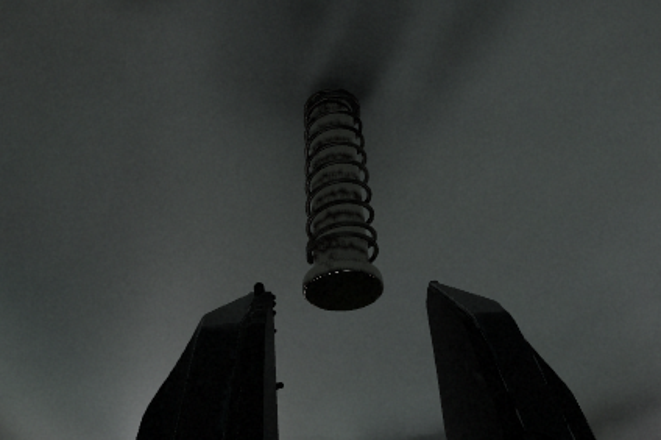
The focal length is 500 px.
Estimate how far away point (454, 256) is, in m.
0.20
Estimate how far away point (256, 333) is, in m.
0.08
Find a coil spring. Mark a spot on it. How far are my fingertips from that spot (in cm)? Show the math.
Where the fingertips would meet: at (346, 295), depth: about 10.8 cm
Coil spring: at (343, 142), depth: about 11.6 cm
Forward = object depth - fingertip depth = 11.6 - 10.8 = 0.8 cm
Right of the fingertips: about 0.0 cm
Down from the fingertips: about -3.6 cm
Straight-line distance = sqrt(forward^2 + right^2 + down^2) = sqrt(0.8^2 + 0.0^2 + (-3.6)^2) = 3.7 cm
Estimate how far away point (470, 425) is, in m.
0.07
